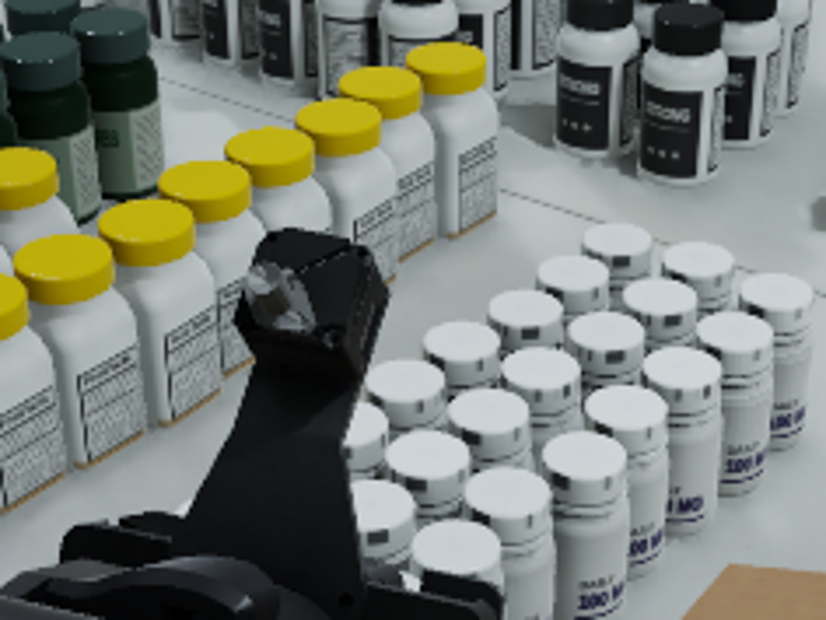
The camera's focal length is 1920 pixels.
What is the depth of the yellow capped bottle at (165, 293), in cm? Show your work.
True size ≈ 10.6 cm
Opposite edges: (141, 199), (195, 412)
Size in pixels = √((195 - 141)² + (412 - 199)²) = 220 px
Distance from the camera = focal length × true size / size in pixels = 1920 × 10.6 / 220 = 92.5 cm
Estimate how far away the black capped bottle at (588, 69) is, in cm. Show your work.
True size ≈ 4.7 cm
Opposite edges: (557, 68), (636, 71)
Size in pixels = √((636 - 557)² + (71 - 68)²) = 79 px
Distance from the camera = focal length × true size / size in pixels = 1920 × 4.7 / 79 = 114.2 cm
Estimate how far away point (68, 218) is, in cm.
95.4
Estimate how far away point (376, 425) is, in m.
0.78
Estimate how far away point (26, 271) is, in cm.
85.1
